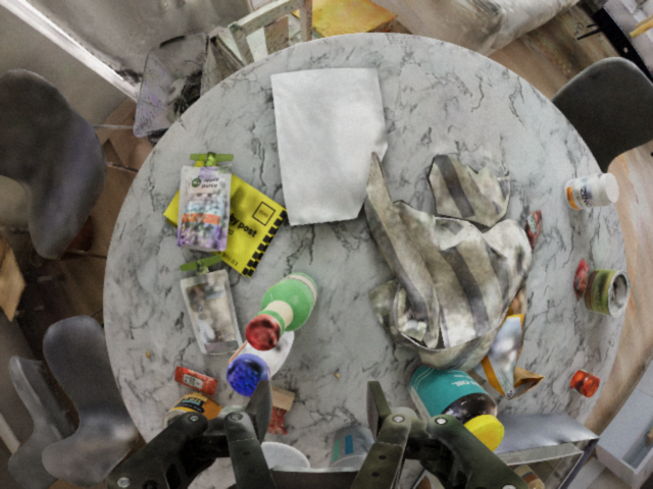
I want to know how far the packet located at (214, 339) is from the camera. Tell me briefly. Its depth is about 33.8 centimetres.
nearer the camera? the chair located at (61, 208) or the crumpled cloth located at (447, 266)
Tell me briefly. The crumpled cloth, I think.
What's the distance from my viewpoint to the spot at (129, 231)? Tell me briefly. Close to 36.4 centimetres.
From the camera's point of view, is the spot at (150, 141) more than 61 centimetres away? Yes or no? yes
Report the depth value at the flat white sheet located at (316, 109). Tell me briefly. Depth: 34.5 centimetres.
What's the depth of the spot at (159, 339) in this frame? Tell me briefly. Depth: 36.5 centimetres.
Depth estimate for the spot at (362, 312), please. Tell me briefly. Its depth is about 36.3 centimetres.
